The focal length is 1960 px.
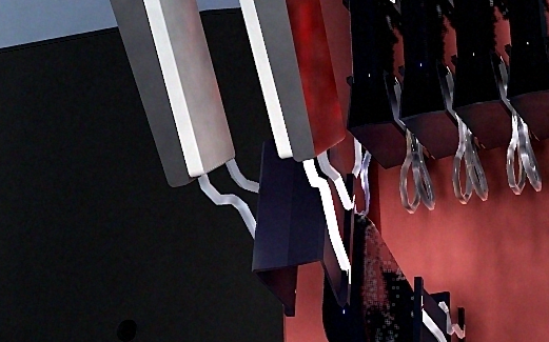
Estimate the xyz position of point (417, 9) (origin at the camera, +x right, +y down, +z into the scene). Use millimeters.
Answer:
(42, -48, 579)

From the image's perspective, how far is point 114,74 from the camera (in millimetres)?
1154

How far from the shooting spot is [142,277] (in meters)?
1.097

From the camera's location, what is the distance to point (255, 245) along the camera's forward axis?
386 mm

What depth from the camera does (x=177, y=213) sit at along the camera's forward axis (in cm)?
110.3

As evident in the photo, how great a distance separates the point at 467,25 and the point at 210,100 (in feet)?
0.676

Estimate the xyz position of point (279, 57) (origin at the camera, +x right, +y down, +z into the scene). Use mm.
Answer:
(1, -21, 358)

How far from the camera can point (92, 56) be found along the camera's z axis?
45.84 inches

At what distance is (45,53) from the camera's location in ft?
3.867

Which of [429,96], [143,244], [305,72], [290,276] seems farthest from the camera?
[143,244]

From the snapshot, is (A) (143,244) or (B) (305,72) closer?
(B) (305,72)

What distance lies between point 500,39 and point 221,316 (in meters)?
0.507

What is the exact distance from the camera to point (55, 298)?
43.87 inches

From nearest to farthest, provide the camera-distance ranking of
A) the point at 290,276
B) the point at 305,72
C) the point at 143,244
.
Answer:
the point at 305,72 < the point at 290,276 < the point at 143,244

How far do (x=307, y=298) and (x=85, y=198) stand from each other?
557mm

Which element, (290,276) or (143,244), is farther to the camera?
(143,244)

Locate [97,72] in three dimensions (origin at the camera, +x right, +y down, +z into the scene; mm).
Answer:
(-104, -58, 1159)

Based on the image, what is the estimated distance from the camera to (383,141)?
1.922 ft

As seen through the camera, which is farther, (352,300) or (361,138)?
(361,138)

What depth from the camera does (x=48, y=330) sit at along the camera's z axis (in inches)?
43.64

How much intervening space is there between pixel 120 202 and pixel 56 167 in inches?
2.01

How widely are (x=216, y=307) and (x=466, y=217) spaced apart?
495 millimetres

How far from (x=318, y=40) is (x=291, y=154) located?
0.077 ft
